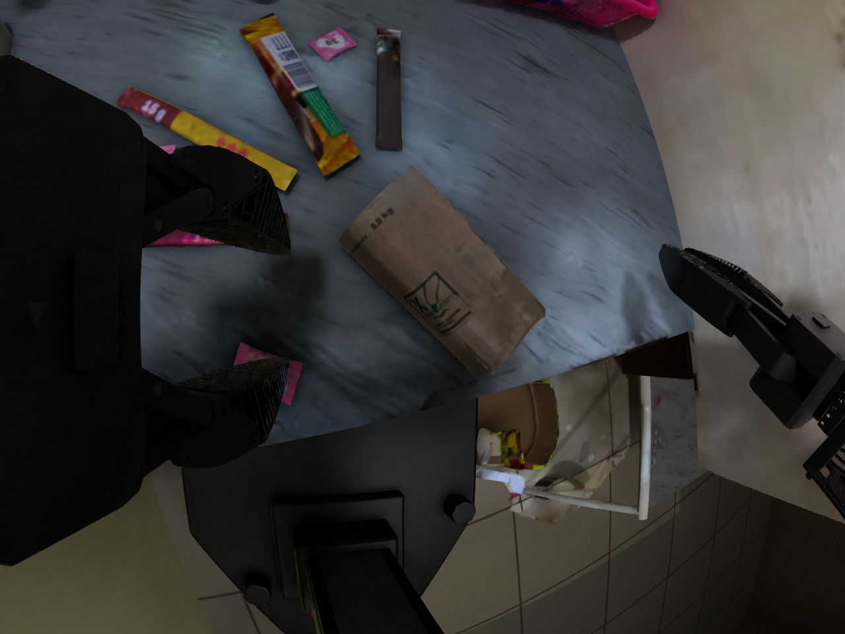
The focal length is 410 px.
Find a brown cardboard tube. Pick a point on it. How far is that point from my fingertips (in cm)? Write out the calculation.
Where the fingertips would meet: at (283, 306), depth ≈ 20.0 cm
Brown cardboard tube: at (453, 267), depth ≈ 26.5 cm
Forward = object depth - fingertip depth = 26.5 - 20.0 = 6.5 cm
Right of the fingertips ≈ 9.0 cm
Down from the fingertips ≈ -2.7 cm
Distance = sqrt(forward^2 + right^2 + down^2) = sqrt(6.5^2 + 9.0^2 + (-2.7)^2) = 11.4 cm
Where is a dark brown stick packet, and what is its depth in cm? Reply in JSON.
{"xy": [388, 135], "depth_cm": 30.3}
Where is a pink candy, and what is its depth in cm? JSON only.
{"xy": [334, 47], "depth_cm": 29.1}
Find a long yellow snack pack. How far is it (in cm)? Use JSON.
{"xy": [171, 116], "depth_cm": 24.4}
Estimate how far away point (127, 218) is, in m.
0.066
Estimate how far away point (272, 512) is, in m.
0.644
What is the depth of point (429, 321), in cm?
28.1
